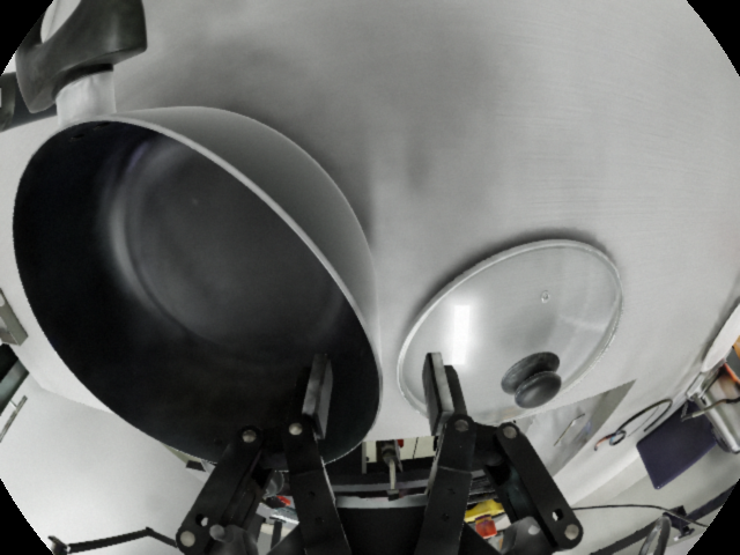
- the surface at column 486, row 57 left or right of hand: Right
- the surface at column 141, row 308 L/R of the jaws: Left
- range to the surface at column 372, row 125 from gripper tips: 5.2 inches
- the surface at column 486, row 57 offset from the fingertips along pointing direction: 3.0 inches
- remaining TCP advance to the surface at column 141, row 308: 2.7 inches
